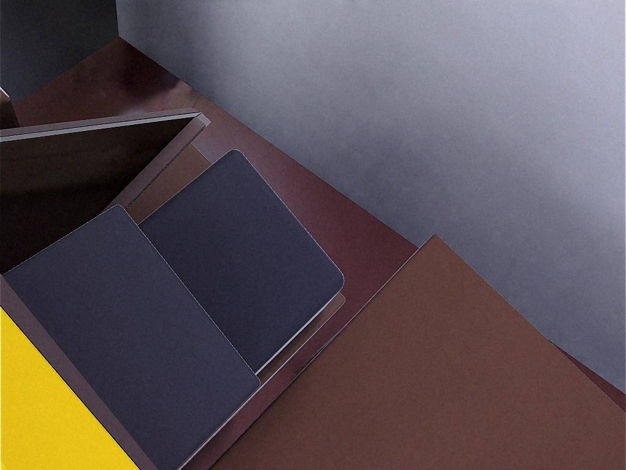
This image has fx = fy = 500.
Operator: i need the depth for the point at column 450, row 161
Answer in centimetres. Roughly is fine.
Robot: ~125 cm
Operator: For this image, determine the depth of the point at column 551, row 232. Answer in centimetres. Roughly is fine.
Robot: ~124 cm
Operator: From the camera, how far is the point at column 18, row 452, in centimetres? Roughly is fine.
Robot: ~22 cm
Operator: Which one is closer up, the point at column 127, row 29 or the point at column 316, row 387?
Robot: the point at column 316, row 387
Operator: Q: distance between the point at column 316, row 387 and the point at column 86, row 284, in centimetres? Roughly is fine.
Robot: ~34 cm
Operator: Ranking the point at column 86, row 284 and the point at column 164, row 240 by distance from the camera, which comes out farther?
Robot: the point at column 164, row 240
